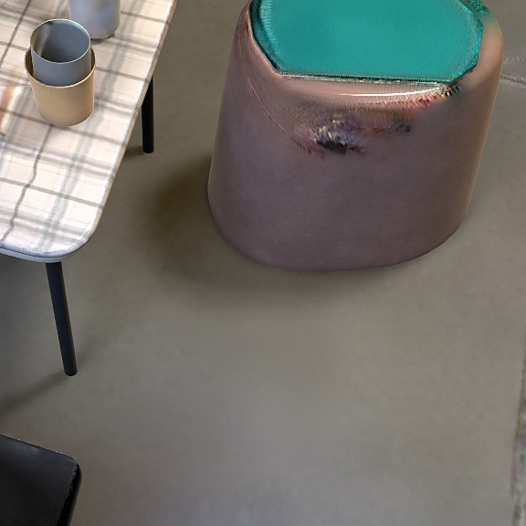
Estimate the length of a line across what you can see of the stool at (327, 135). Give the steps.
Real span ~ 44.0 cm
Edges: (215, 135), (486, 135)
Apparent span = 486 - 215 = 271 px
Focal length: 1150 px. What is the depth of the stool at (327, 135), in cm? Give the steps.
Distance from the camera = focal length * real span / apparent span = 1150 * 44.0 / 271 = 186.7 cm
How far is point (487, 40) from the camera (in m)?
1.755
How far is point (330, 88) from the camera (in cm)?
166.5
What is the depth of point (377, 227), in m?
1.934
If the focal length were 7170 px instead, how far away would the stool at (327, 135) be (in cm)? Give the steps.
Distance from the camera = focal length * real span / apparent span = 7170 * 44.0 / 271 = 1164.1 cm
